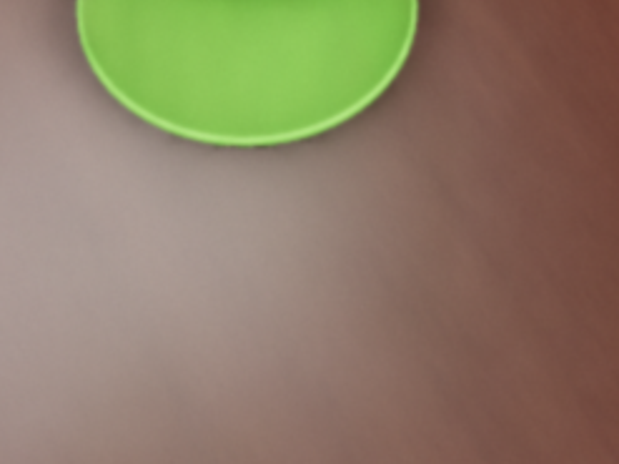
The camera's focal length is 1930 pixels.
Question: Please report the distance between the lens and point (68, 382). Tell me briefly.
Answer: The distance between the lens and point (68, 382) is 31.0 cm.

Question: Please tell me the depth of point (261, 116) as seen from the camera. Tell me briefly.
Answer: In this image, the depth of point (261, 116) is roughly 32.7 cm.

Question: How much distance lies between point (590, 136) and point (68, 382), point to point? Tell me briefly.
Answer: A straight line from point (590, 136) to point (68, 382) would be 9.8 cm long.

